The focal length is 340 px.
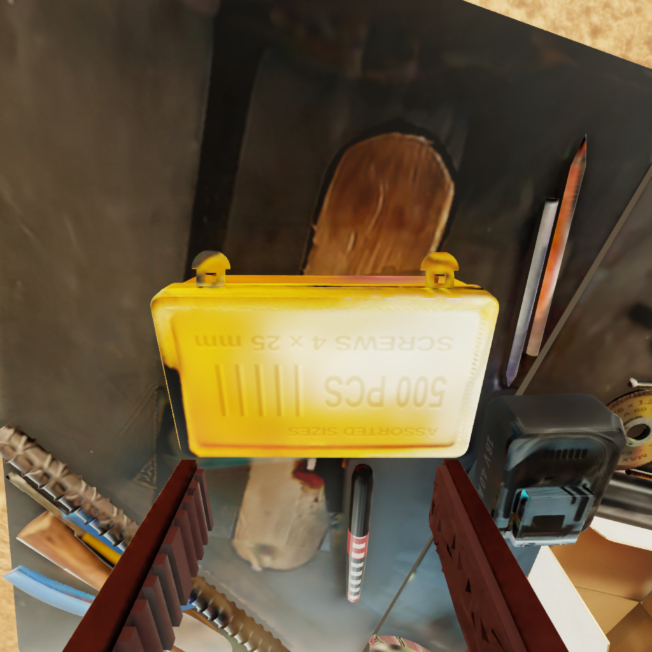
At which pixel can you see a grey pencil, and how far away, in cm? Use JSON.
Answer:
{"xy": [536, 272], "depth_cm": 21.0}

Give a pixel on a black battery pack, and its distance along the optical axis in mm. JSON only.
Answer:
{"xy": [574, 439], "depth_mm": 218}

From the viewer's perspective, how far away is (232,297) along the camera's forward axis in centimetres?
16.6

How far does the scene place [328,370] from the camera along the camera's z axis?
0.601 feet

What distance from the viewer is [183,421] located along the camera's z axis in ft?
0.640

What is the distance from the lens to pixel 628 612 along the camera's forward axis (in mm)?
349

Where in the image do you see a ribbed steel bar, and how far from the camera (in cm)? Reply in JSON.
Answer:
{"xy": [118, 524], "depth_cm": 27.7}

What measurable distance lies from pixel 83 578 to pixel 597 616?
504 millimetres

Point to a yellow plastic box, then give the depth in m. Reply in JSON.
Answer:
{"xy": [248, 365], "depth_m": 0.182}

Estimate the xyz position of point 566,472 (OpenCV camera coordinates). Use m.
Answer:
(0.164, 0.100, 0.231)

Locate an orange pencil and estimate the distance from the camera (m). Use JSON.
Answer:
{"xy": [568, 200], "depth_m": 0.195}

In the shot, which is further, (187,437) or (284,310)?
(187,437)

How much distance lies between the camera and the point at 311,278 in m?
0.206

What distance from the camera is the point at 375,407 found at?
19.3 cm

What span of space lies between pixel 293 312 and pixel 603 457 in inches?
8.94

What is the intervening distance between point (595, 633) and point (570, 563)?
3.24 inches

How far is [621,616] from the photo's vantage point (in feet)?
1.152

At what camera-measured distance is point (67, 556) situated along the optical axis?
28.8cm

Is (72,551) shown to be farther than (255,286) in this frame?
Yes

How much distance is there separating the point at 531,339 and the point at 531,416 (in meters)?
0.051

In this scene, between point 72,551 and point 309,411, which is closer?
point 309,411

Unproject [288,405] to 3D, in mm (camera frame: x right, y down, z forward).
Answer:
(-21, 45, 192)
